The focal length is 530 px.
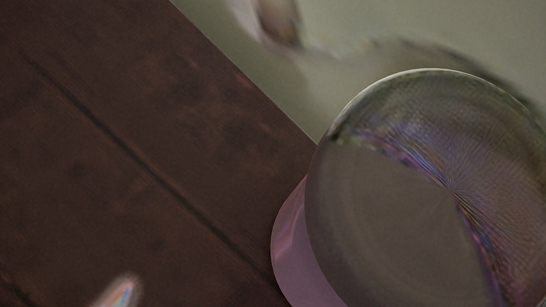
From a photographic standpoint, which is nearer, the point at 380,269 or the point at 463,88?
the point at 380,269

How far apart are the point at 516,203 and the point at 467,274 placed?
2.9cm

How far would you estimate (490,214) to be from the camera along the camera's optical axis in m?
0.165

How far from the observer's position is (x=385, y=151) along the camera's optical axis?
0.167 m

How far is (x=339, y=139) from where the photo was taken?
0.165 metres

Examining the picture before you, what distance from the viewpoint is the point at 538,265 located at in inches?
6.35

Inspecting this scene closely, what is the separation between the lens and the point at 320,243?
0.529 feet

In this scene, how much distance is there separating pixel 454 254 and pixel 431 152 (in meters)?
0.032

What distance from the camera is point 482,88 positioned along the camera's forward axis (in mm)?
176

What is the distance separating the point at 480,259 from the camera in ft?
0.528

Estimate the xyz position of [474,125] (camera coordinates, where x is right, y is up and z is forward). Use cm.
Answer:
(6.6, 0.9, 17.3)

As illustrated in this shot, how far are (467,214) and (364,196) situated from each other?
3.3 cm

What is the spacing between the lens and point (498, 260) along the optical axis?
0.530ft

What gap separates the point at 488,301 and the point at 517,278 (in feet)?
0.041

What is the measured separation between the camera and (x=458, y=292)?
157mm

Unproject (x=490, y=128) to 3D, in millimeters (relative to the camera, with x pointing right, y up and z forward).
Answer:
(72, 8, 174)

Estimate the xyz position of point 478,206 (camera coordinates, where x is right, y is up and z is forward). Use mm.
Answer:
(64, -17, 166)

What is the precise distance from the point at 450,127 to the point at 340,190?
0.044 meters

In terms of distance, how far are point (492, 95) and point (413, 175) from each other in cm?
4.0
